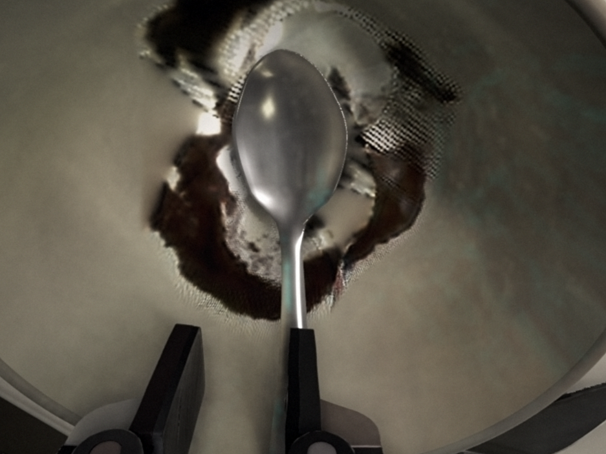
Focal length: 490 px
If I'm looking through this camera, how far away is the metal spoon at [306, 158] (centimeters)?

Maybe 13.8 centimeters.

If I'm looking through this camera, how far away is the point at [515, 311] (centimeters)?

Maybe 12.7 centimeters.

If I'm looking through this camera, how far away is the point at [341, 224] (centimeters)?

Maybe 15.9 centimeters.

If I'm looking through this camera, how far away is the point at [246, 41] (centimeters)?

Maybe 12.4 centimeters.

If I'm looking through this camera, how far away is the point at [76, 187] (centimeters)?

Maybe 13.3 centimeters.

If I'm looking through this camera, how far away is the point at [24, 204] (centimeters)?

Maybe 11.5 centimeters.

